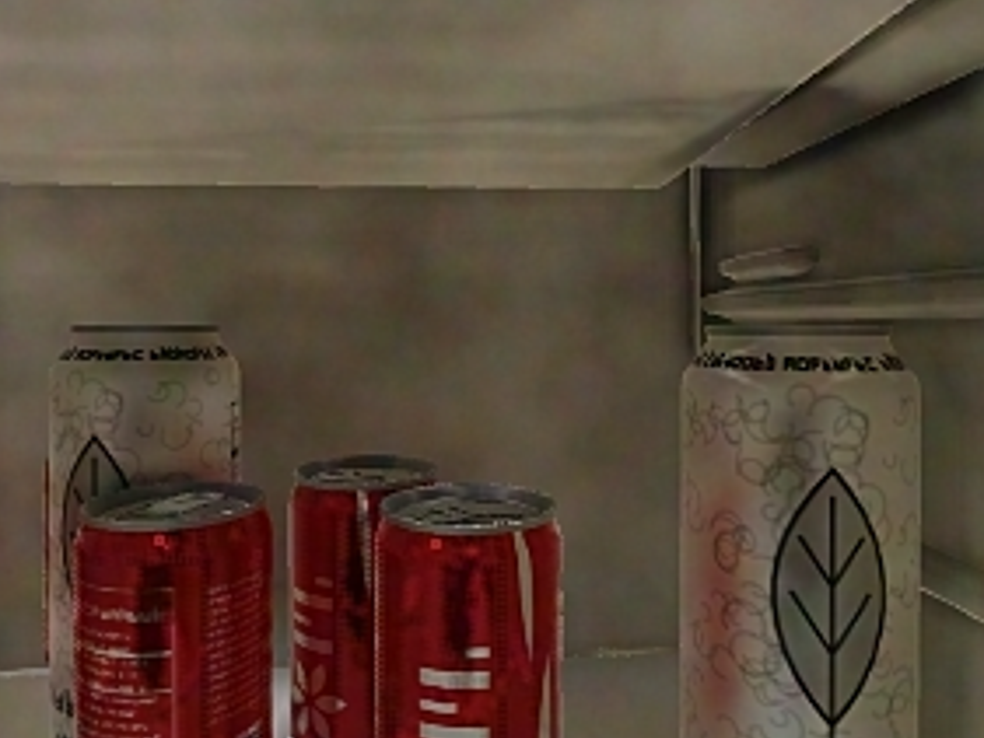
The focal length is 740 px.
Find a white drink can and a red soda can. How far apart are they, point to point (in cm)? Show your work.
White drink can: pixel (758, 729), depth: about 20.1 cm
Red soda can: pixel (449, 652), depth: about 19.5 cm
Gap across the image: about 8.6 cm
Depth gap = 20.1 - 19.5 = 0.6 cm
Straight-line distance = sqrt(gap across the image^2 + depth gap^2) = sqrt(8.6^2 + 0.6^2) = 8.6 cm
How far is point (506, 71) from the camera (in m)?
0.203
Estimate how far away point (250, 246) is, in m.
0.382
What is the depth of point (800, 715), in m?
0.196
